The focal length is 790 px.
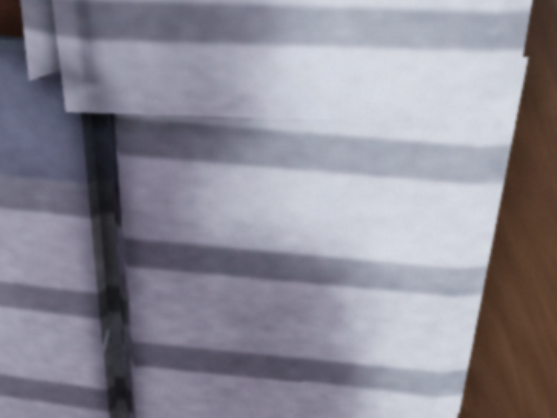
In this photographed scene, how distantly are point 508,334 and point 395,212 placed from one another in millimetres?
51

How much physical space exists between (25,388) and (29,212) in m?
0.048

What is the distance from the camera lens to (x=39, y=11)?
14.1cm

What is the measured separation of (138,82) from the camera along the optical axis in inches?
5.54

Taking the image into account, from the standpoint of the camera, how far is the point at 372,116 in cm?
14.4

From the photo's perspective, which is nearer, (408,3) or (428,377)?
(408,3)

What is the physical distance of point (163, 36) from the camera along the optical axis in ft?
0.449

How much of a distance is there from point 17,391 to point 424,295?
0.330 ft

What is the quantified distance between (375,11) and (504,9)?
0.071ft

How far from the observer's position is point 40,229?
6.68 inches

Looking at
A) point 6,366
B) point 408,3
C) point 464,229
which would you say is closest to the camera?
point 408,3

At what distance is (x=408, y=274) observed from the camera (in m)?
0.159

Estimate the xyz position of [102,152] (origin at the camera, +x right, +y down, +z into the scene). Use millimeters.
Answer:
(-36, -11, 164)

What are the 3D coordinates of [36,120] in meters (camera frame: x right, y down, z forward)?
(-0.048, -0.017, 0.158)

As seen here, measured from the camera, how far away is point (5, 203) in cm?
16.8

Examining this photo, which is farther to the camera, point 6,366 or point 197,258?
point 6,366

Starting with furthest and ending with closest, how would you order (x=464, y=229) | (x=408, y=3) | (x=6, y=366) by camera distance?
1. (x=6, y=366)
2. (x=464, y=229)
3. (x=408, y=3)

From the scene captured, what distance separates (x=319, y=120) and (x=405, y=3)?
0.026 metres

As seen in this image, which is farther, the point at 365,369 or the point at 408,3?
the point at 365,369

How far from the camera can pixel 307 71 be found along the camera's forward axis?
0.139 metres

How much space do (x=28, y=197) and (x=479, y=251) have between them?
0.093 meters

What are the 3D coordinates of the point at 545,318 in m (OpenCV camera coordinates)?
(0.061, 0.025, 0.179)

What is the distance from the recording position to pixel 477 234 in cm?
15.5
